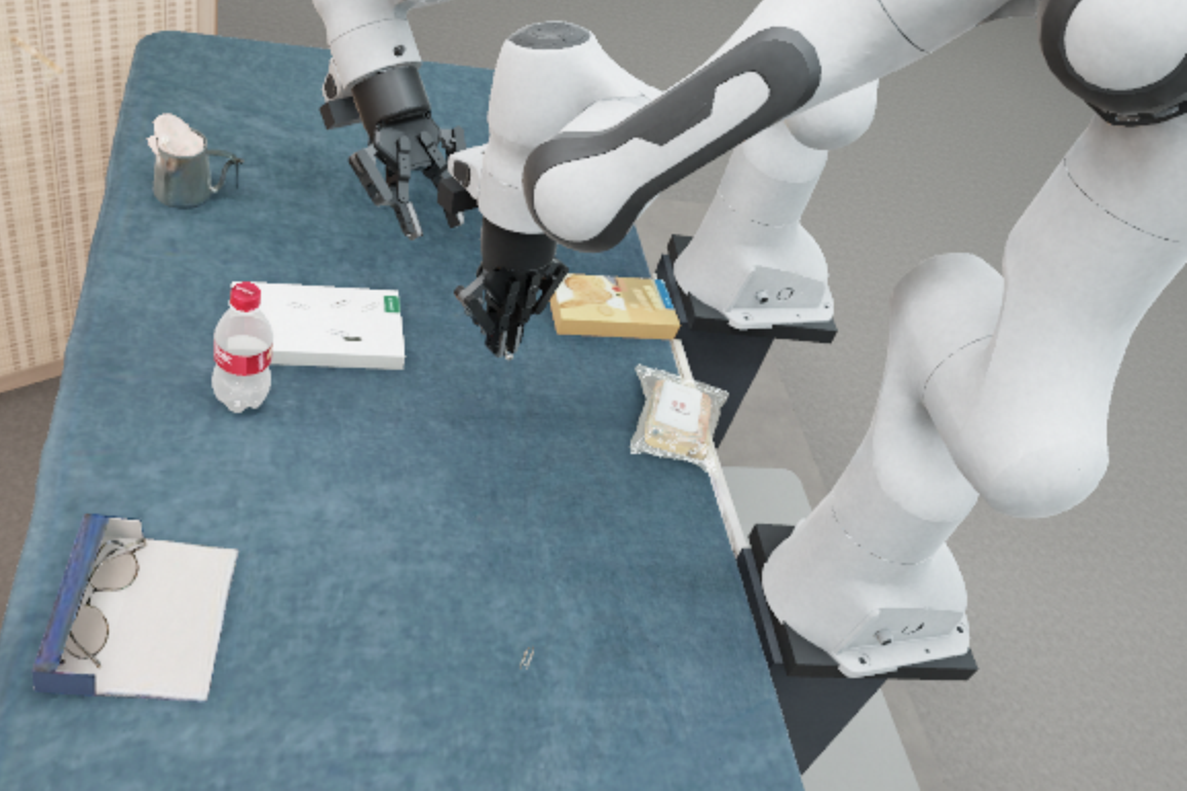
Of the clear bottle located at (243,370) and the dark framed eyeglasses, the camera is closer to the dark framed eyeglasses.
The real-world width of the clear bottle located at (243,370) is close to 57 mm.
The photo places the plastic wrapped bread at a depth of 1268 mm.
